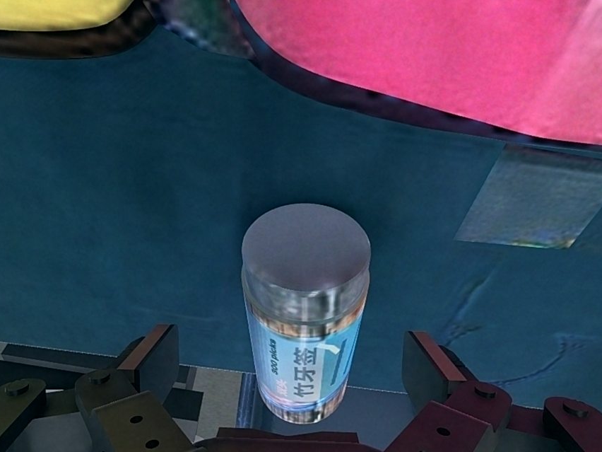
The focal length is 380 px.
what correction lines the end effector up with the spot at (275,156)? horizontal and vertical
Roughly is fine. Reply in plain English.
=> 1 cm to the left and 7 cm up, then it's aligned.
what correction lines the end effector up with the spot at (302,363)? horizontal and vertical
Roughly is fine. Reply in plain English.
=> 1 cm to the right and 1 cm down, then it's aligned.
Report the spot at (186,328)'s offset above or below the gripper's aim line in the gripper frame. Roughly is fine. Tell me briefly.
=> Move 3 cm down.
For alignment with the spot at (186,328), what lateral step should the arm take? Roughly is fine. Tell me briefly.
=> Around 7 cm to the left.
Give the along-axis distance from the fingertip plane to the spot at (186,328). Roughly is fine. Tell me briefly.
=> 9 cm ahead.
